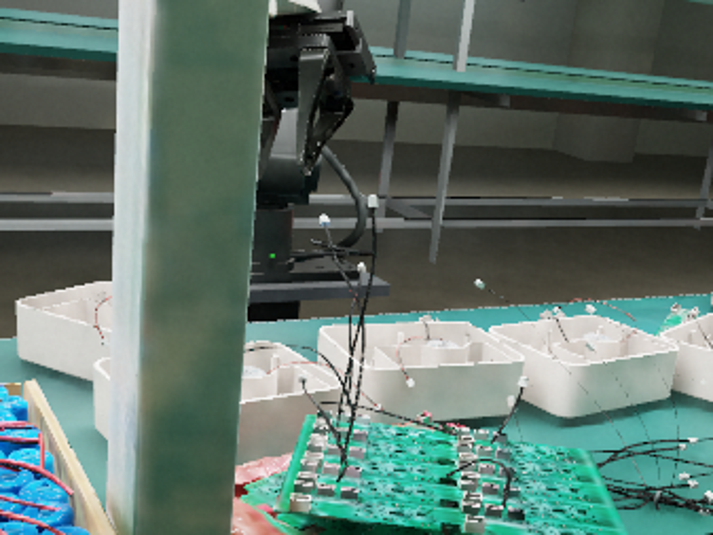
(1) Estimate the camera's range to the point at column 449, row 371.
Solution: Looks like 63.9 cm.
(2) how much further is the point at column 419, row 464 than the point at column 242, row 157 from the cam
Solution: It's 13.1 cm deeper.
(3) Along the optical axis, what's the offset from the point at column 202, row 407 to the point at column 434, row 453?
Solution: The point at column 434, row 453 sits 12.6 cm further back.
